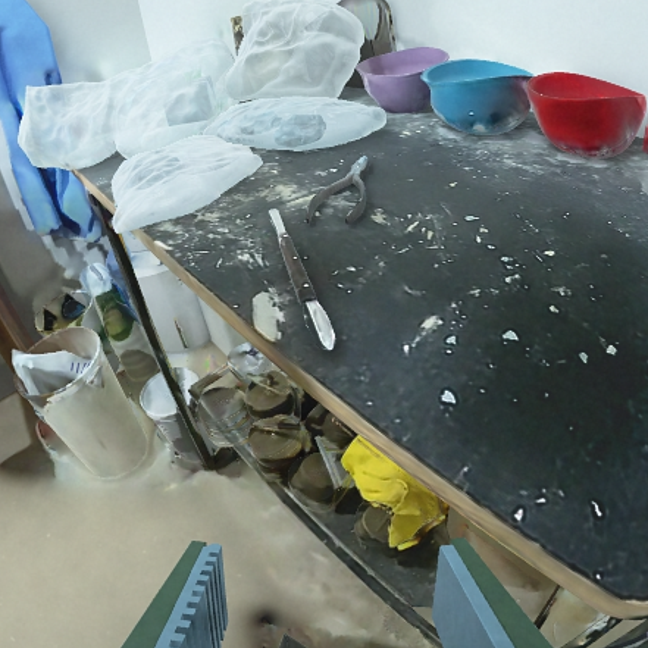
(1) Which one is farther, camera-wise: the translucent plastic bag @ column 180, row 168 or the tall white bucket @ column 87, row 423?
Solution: Looks like the tall white bucket.
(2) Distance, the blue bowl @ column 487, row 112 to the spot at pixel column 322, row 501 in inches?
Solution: I get 25.4 inches.
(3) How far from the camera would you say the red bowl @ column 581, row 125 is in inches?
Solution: 13.8 inches.
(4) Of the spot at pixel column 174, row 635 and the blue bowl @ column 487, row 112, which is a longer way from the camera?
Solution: The blue bowl @ column 487, row 112 is the farther one.
